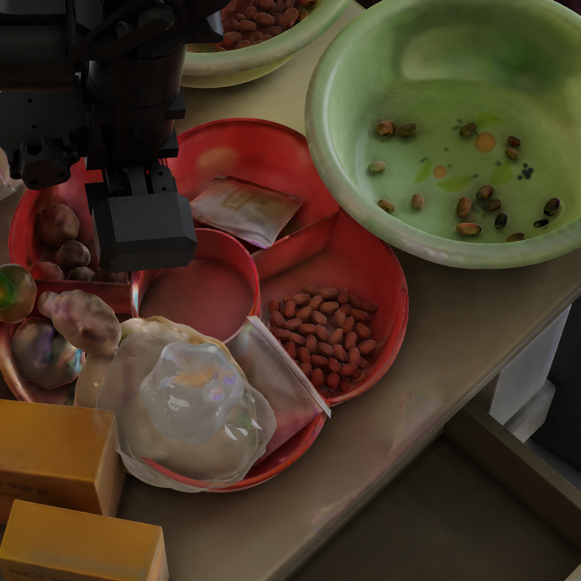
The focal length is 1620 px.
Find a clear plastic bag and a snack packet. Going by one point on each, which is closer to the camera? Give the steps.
Clear plastic bag: pixel (217, 436), depth ≈ 100.4 cm
Snack packet: pixel (258, 210), depth ≈ 114.8 cm
Compare the depths: 100.4 < 114.8
Closer: clear plastic bag
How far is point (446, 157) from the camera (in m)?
1.20
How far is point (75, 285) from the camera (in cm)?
110.8
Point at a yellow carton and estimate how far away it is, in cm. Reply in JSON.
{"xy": [57, 572], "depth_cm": 96.7}
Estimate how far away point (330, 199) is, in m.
1.15
